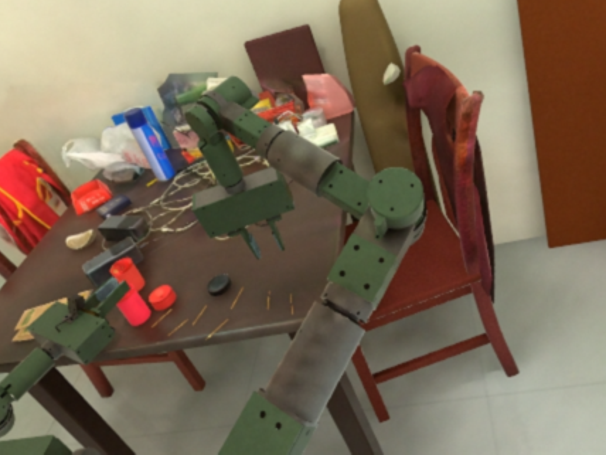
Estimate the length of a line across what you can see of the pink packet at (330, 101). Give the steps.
Real size ≈ 14.0 cm
Endpoints: (325, 73), (334, 117)
Apparent size = √((334 − 325)² + (117 − 73)²) = 45 px
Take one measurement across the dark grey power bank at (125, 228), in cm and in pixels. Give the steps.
Real size ≈ 13.7 cm
Endpoints: (97, 228), (148, 228)
Apparent size = 148 − 97 = 51 px
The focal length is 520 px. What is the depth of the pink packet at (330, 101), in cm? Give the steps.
Depth = focal length × real size / apparent size = 520 × 14.0 / 45 = 161.8 cm
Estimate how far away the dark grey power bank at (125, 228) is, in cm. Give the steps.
Depth = focal length × real size / apparent size = 520 × 13.7 / 51 = 139.7 cm
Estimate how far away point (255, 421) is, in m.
0.539
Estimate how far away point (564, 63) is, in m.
1.581
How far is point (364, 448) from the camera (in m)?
1.306
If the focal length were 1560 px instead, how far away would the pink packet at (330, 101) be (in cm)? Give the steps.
Depth = focal length × real size / apparent size = 1560 × 14.0 / 45 = 485.3 cm
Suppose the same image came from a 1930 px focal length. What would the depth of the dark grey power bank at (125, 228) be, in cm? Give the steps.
Depth = focal length × real size / apparent size = 1930 × 13.7 / 51 = 518.5 cm
